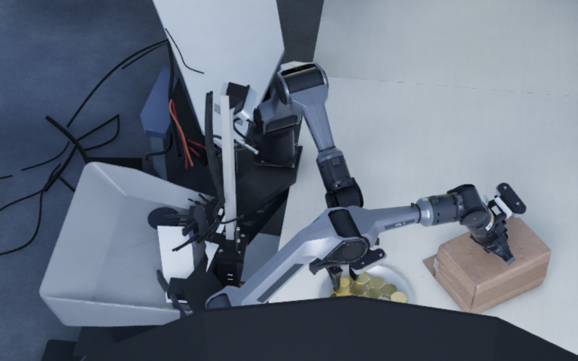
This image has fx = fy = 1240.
how far behind the spot at pixel (x=388, y=344), depth-wise, is the spot at pixel (x=157, y=179)? Round it.
=> 1.7 m
how far behind the spot at pixel (x=206, y=331), depth-wise, is the spot at pixel (x=427, y=53)? Round it.
=> 2.1 m
Farther one, the spot at pixel (x=322, y=141) or the spot at pixel (x=25, y=318)?
=> The spot at pixel (x=25, y=318)
